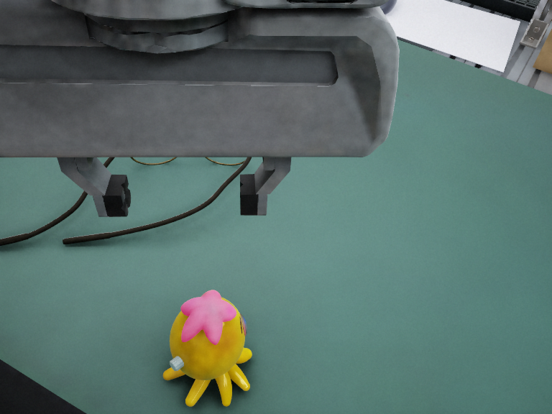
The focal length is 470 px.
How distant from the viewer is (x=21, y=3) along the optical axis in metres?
0.17

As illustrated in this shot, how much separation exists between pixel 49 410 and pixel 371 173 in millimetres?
356

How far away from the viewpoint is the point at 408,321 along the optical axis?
371 mm

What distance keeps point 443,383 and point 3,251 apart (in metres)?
0.35

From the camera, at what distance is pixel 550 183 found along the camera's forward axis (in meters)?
0.52

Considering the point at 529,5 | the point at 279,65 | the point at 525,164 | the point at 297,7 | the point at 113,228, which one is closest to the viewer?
the point at 297,7

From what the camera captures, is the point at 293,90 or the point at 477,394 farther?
the point at 477,394

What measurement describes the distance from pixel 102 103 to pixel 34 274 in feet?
0.72

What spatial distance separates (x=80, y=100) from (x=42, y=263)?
0.22 m

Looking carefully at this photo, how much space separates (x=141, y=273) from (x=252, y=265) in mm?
89

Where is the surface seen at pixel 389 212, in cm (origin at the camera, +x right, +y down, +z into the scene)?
(11.0, 0.5, 45.9)

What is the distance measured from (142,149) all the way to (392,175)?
0.34 m

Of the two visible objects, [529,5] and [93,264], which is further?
[529,5]

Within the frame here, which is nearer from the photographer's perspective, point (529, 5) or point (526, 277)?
point (526, 277)

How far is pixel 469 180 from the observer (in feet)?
1.67

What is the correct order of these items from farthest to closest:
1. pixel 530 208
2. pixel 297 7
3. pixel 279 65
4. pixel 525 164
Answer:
pixel 525 164 > pixel 530 208 > pixel 279 65 > pixel 297 7

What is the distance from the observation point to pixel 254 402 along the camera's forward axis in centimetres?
31.1

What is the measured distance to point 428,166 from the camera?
20.44 inches

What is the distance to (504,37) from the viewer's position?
80.4 cm

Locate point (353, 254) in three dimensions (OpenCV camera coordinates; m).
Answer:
(0.068, 0.041, 0.415)

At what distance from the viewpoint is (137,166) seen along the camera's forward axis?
1.525 ft

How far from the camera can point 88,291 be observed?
0.36m

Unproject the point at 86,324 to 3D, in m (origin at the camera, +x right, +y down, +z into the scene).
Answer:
(-0.135, 0.084, 0.338)
